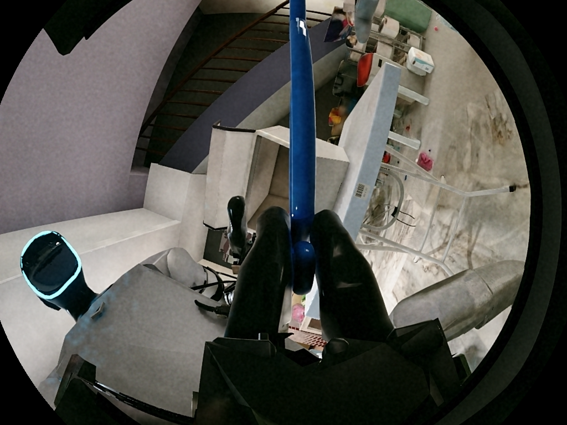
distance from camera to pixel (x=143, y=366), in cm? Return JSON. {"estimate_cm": 11.9}
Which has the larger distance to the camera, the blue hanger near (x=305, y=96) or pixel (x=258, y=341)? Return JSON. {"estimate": "blue hanger near (x=305, y=96)"}
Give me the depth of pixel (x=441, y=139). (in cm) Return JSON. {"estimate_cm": 112.3}
